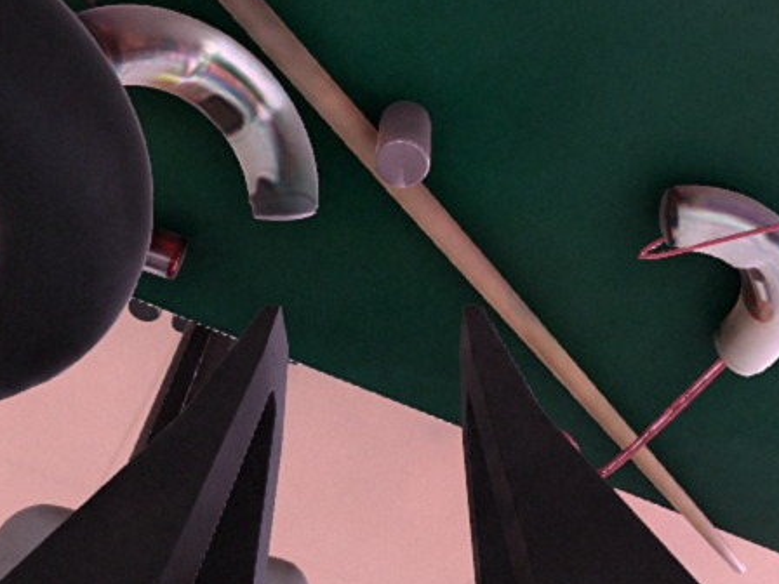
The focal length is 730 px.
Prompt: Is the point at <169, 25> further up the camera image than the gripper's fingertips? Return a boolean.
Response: True

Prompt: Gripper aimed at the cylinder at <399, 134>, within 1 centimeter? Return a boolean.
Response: False

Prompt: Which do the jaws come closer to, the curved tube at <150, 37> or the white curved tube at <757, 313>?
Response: curved tube

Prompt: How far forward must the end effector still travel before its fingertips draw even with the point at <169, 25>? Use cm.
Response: 3.5

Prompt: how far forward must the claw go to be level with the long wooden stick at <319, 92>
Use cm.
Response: 4.1

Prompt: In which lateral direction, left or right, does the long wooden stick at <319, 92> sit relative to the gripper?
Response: left

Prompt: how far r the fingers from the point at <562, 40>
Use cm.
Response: 6.8

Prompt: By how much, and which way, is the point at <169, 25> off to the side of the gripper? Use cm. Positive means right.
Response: -3.7

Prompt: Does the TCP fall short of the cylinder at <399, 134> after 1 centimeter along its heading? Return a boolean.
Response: True

